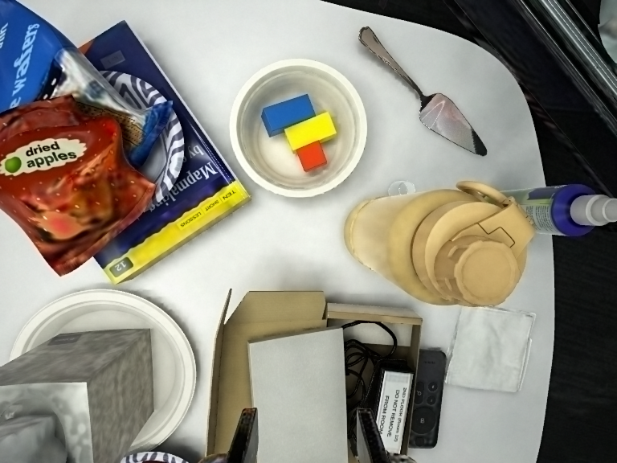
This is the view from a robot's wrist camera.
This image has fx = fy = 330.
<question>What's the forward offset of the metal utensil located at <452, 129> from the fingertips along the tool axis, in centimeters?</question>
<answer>29.6</answer>
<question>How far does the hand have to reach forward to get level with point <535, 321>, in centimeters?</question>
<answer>30.2</answer>
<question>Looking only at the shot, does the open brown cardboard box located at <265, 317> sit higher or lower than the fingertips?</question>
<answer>Higher.</answer>
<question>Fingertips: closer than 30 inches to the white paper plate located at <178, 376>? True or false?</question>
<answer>True.</answer>
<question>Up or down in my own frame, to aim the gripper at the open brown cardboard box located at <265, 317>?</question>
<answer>down</answer>
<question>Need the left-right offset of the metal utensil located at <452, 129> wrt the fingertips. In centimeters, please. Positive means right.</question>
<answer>19.4</answer>
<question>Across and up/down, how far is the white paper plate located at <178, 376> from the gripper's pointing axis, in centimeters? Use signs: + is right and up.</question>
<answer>(-16.9, -11.6)</answer>
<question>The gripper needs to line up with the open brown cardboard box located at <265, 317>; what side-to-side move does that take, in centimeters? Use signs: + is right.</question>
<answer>-4.8</answer>
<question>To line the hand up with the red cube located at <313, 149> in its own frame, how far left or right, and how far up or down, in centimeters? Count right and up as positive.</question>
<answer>(0.7, 17.4)</answer>
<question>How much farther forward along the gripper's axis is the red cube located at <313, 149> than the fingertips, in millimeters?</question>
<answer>250</answer>
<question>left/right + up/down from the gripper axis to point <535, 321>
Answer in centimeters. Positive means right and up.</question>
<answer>(32.4, -5.8)</answer>
